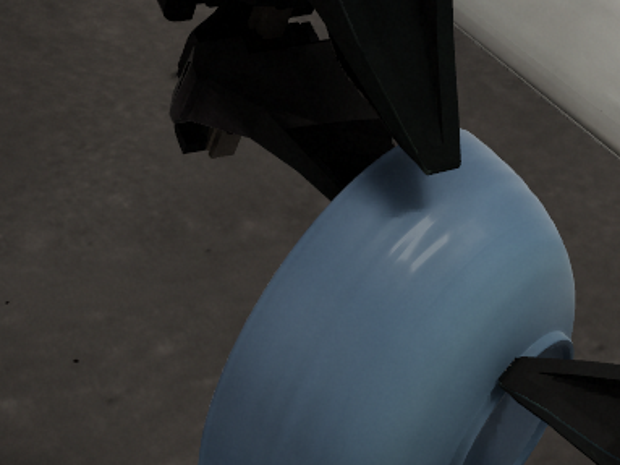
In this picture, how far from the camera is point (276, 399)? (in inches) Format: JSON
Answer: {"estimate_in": 16.5}
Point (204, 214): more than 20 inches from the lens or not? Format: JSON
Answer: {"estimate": true}
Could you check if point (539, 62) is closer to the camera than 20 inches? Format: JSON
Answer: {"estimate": false}
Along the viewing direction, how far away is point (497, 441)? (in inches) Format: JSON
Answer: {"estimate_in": 17.8}
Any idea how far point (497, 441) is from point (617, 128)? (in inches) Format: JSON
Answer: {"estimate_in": 13.1}
